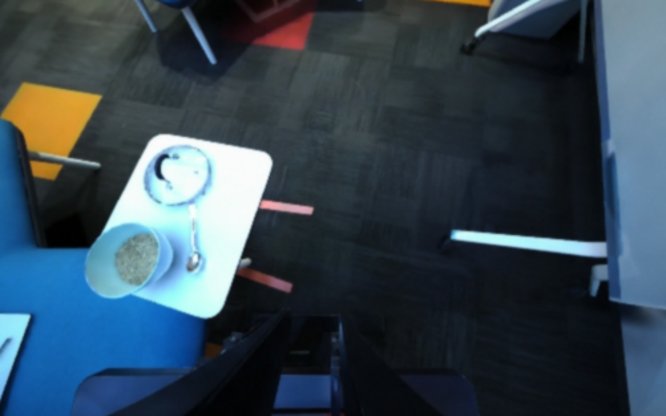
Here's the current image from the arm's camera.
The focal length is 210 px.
Input: Where along the depth axis is pixel (88, 229), counting from the camera?
Output: Around 47.7in.
Input: In terms of depth, which comes first from the camera: the silver spoon @ (193, 263) or pixel (630, 227)?
Output: The silver spoon @ (193, 263).
Input: For this image, determine the depth of the glass pot lid @ (186, 170).
Output: Around 21.4in.
Input: Depth estimate for the light blue bowl @ (109, 286), please.
Output: Around 17.9in.
Input: I'd like to know which is nearer the camera: pixel (235, 113) or pixel (116, 347).
Output: Pixel (116, 347).
Input: Checking: how far is pixel (492, 113) from my camera right now?
Output: Around 50.0in.
Input: Taking pixel (133, 359) as the closer one, how much farther is pixel (327, 290)?
Output: Around 17.4in.
Input: How far apart, point to point, are the glass pot lid @ (186, 170) and pixel (327, 290)?
Output: Around 31.6in.
